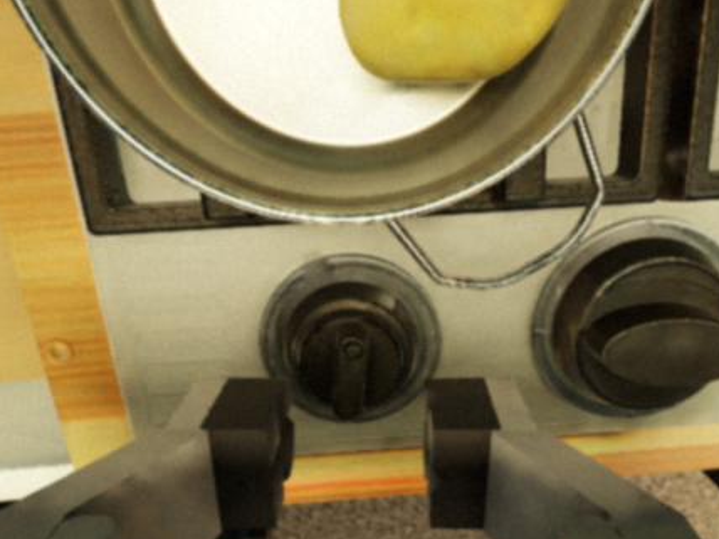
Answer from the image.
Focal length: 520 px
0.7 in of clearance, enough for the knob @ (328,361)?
Nope.
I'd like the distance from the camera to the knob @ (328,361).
5.1 in.
